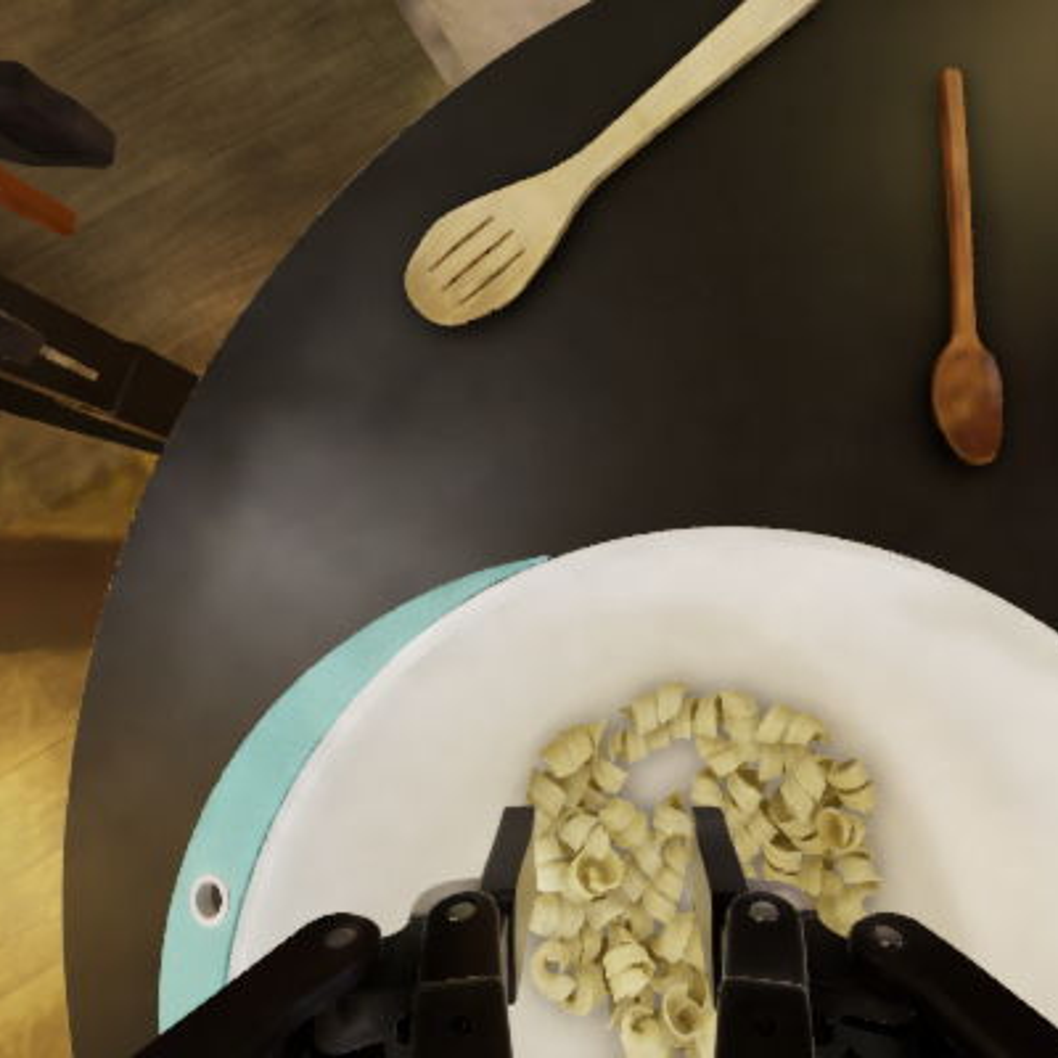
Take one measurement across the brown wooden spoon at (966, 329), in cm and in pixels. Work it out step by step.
True span ≈ 17.6 cm
Edges: (966, 148), (966, 462)
Span in pixels = 462 − 148 = 314 px
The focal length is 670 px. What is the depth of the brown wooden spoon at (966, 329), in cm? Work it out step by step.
Distance = focal length × true span ÷ span in pixels = 670 × 17.6 ÷ 314 = 37.6 cm
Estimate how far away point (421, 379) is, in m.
0.369
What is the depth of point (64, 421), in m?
0.866
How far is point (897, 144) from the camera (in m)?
0.381
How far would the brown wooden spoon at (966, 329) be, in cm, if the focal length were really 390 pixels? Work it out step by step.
Distance = focal length × true span ÷ span in pixels = 390 × 17.6 ÷ 314 = 21.9 cm
